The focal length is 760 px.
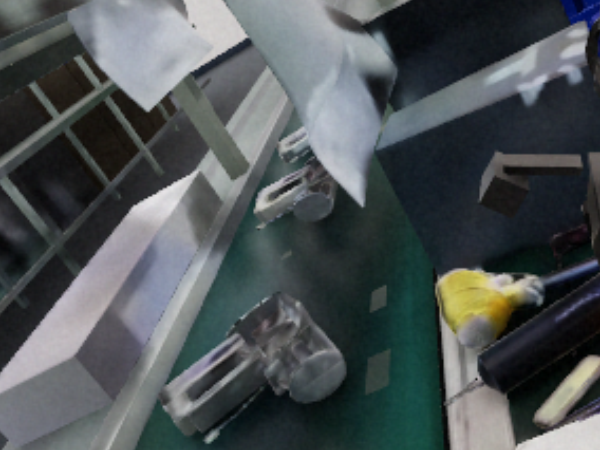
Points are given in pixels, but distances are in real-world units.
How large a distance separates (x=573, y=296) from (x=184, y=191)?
1054mm

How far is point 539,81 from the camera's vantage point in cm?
69.1

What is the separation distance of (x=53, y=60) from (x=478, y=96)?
32.22 inches

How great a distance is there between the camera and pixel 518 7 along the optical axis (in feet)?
3.254

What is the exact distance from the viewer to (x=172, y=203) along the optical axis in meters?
1.493

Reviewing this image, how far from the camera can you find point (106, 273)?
130.2 centimetres

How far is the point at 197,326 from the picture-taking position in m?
1.205

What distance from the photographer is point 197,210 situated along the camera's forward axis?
1535 mm

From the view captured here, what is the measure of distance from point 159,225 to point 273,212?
212 mm

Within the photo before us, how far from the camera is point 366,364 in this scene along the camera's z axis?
818 mm

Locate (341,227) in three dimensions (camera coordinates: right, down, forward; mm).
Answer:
(68, 5, 1225)

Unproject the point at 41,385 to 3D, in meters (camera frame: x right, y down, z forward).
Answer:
(-0.350, 0.219, 1.040)

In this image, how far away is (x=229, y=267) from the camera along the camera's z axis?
136.9 centimetres

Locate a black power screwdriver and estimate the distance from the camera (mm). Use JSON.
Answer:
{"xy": [554, 334], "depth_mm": 572}
